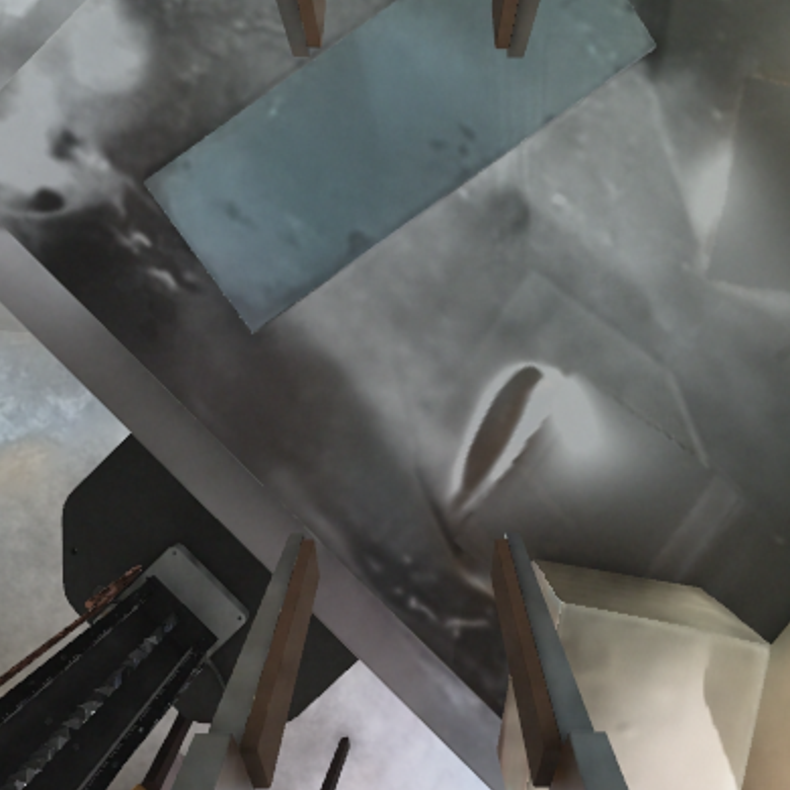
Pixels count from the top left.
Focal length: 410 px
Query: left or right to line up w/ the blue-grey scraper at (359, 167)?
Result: left
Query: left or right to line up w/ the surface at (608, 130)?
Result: right
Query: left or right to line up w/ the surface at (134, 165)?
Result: left
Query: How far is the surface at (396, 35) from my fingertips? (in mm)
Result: 191 millimetres
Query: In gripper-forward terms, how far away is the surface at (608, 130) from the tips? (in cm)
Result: 11.4 centimetres
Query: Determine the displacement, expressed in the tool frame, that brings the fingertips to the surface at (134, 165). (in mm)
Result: left 110 millimetres, then up 98 millimetres, then forward 109 millimetres
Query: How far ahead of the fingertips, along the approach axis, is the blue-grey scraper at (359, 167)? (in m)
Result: 0.106 metres
